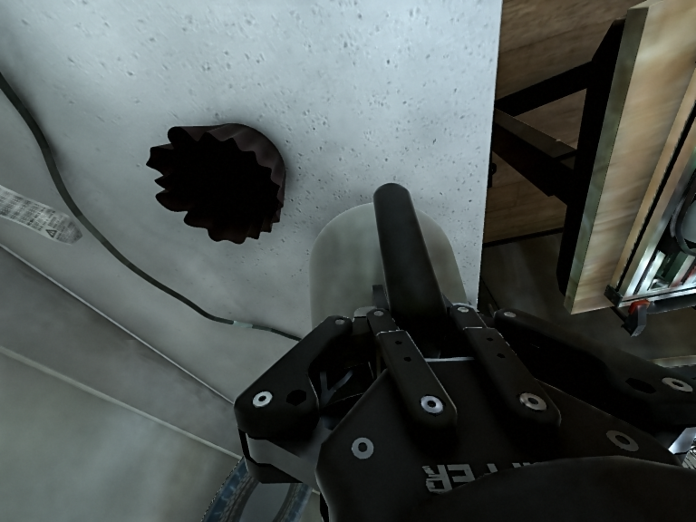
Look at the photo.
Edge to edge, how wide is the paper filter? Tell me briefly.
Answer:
About 111 mm across.
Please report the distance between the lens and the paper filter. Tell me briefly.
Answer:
I'd say 266 mm.
